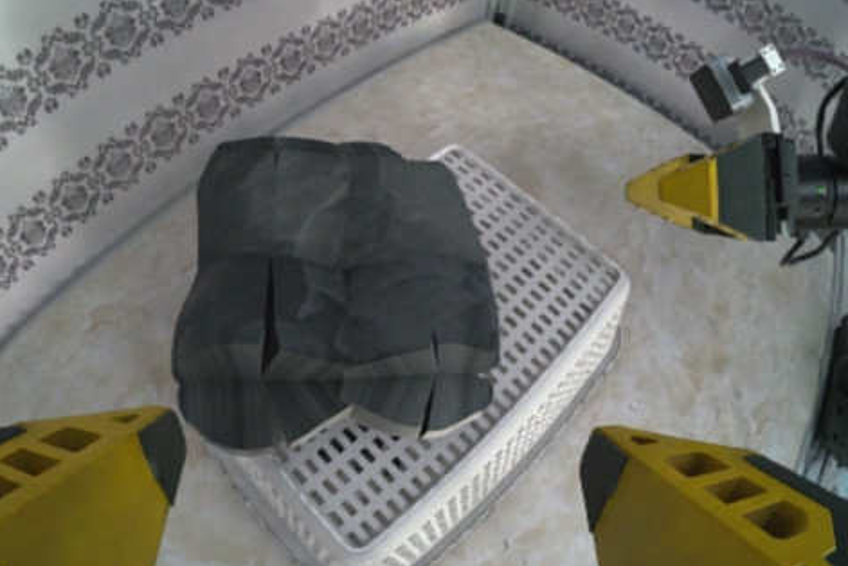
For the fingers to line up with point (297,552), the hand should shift 6.9 cm left.
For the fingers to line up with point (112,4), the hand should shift 24.9 cm left.
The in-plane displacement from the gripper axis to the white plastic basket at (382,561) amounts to 0.3 cm left and 16.4 cm down.
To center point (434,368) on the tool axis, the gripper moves 2.1 cm right and 5.4 cm down.
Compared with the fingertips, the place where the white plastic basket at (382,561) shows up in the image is lower.
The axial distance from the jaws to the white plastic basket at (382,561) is 6.1 cm.
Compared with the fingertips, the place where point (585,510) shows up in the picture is lower.
